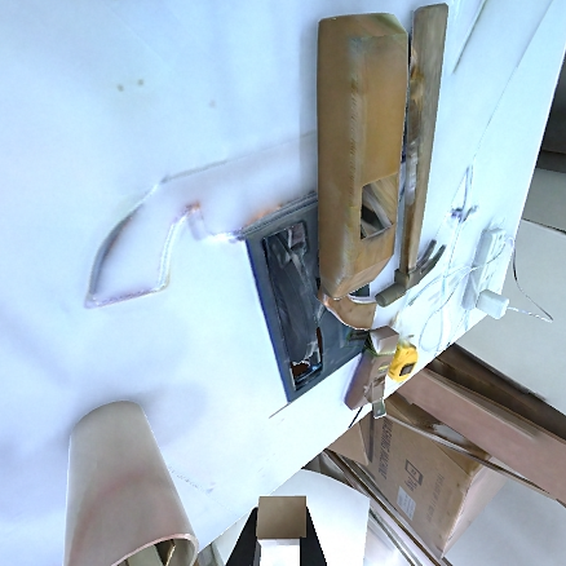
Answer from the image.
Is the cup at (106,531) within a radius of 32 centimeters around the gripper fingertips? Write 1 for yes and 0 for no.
1
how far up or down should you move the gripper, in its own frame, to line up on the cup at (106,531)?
12.1 centimeters down
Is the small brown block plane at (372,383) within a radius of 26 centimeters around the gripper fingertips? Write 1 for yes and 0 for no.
0
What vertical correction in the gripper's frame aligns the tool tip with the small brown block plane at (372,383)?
17.0 centimeters down
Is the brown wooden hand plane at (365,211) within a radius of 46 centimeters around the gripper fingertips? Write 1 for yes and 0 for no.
1
